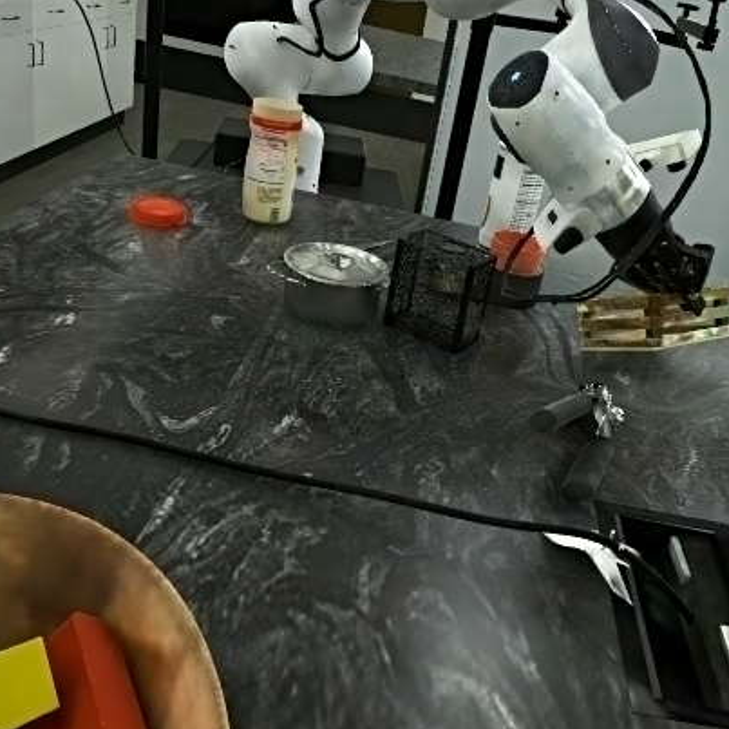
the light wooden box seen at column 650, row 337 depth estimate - 85.9 cm
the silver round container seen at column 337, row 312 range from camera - 91.8 cm
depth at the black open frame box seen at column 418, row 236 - 93.7 cm
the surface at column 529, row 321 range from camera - 102.9 cm
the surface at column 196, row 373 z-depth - 79.4 cm
